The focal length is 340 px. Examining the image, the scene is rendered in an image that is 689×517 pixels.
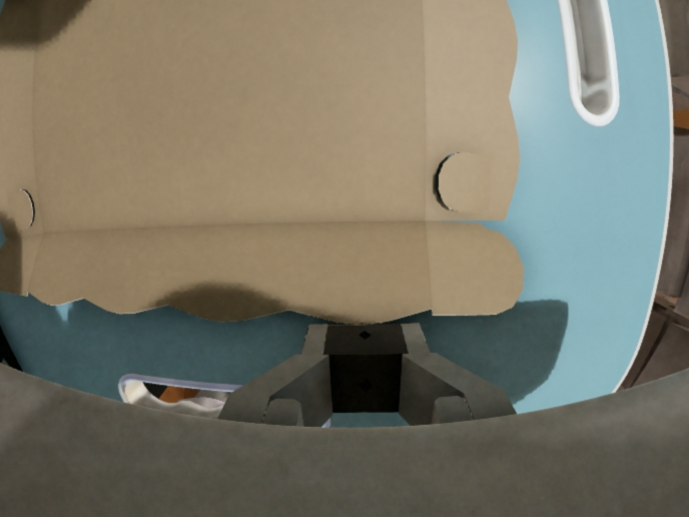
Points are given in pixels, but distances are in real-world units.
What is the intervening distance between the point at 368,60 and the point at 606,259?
4.27 inches

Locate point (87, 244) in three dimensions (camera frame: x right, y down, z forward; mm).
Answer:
(-97, -4, 105)

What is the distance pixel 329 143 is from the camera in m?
0.10

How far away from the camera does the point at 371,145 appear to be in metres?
0.09

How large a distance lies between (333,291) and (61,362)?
162 millimetres

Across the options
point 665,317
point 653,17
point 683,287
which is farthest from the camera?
point 665,317

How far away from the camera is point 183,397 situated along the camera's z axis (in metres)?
0.45

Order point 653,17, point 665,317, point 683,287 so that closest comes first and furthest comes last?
1. point 653,17
2. point 683,287
3. point 665,317

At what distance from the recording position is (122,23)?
8.3 centimetres

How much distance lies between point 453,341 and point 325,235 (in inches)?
2.30

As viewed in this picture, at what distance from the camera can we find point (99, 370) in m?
0.13

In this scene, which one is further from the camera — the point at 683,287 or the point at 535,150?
the point at 683,287

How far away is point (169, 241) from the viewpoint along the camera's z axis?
0.10 meters

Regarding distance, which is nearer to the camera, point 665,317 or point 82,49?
point 82,49

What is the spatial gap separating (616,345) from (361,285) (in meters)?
0.12

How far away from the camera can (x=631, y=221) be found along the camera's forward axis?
3.82 inches

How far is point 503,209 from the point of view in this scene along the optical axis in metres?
0.10

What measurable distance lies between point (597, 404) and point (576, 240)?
8.1 centimetres

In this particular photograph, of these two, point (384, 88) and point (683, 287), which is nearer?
point (384, 88)

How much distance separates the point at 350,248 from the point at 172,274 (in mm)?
56

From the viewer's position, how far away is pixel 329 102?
9.1 cm

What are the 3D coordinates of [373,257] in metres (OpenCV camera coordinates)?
(0.008, 0.000, 0.097)

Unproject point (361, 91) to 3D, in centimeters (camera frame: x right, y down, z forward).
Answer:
(0.4, -4.7, 8.9)
